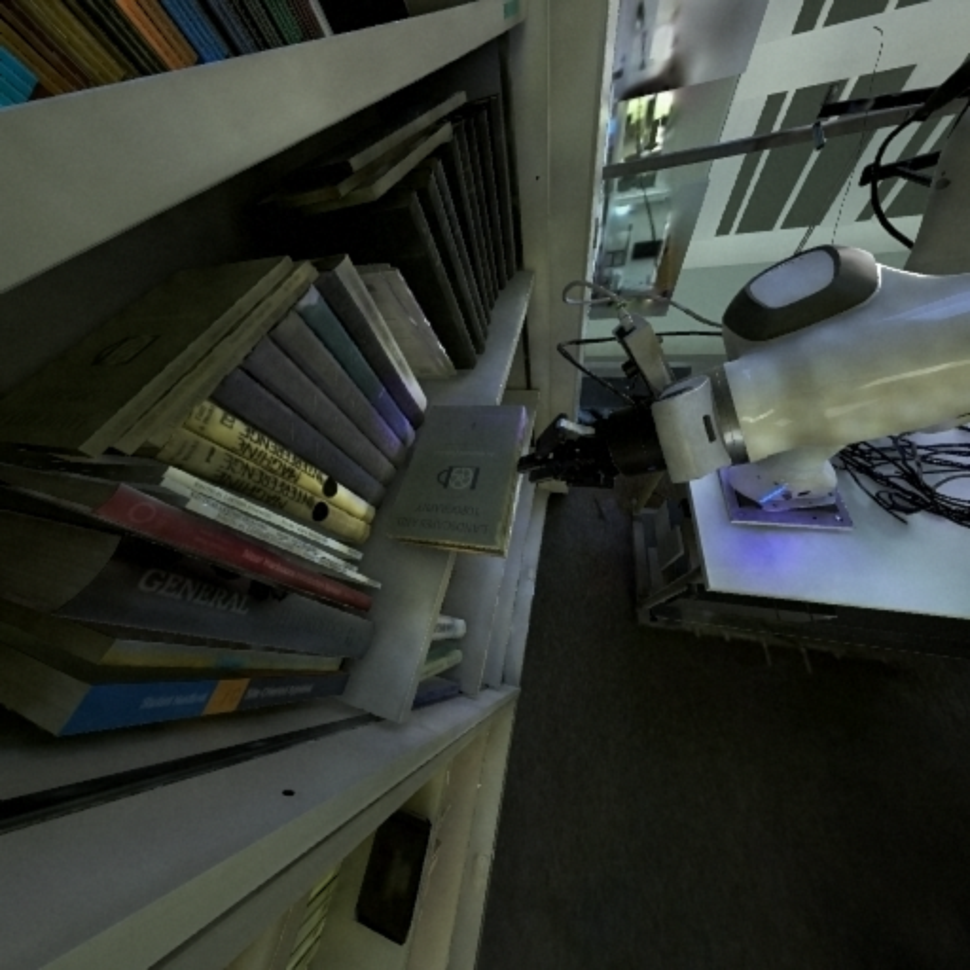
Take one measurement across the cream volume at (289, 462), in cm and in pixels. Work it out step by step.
Actual span ≈ 23.7 cm
Edge pixels: (191, 411), (374, 507)
Apparent span = √((374 - 191)² + (507 - 411)²) = 207 px
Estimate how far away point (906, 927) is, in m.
0.841
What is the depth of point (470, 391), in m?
0.570
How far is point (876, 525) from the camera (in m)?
0.711
